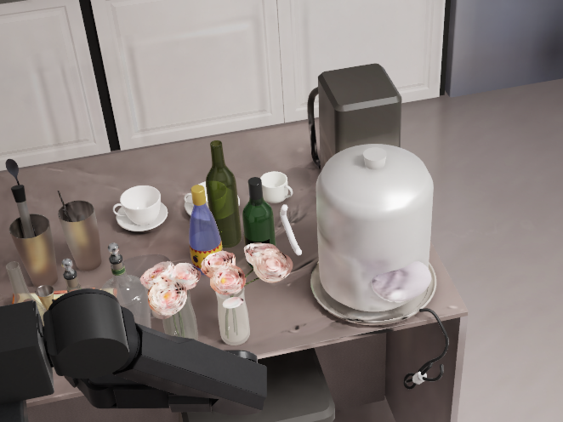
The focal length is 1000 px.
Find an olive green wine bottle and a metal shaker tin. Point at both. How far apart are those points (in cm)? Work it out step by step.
Olive green wine bottle: pixel (228, 213), depth ~ 243.9 cm
Metal shaker tin: pixel (42, 259), depth ~ 235.4 cm
Offset across the image ~ 44.8 cm
Depth offset = 243.9 - 235.4 = 8.5 cm
Distance = sqrt(offset across the image**2 + depth offset**2) = sqrt(44.8**2 + 8.5**2) = 45.6 cm
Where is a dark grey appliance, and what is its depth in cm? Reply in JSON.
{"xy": [372, 110], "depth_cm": 244.3}
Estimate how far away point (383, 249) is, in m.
2.156
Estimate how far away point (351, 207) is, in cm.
210.3
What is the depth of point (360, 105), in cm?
243.1
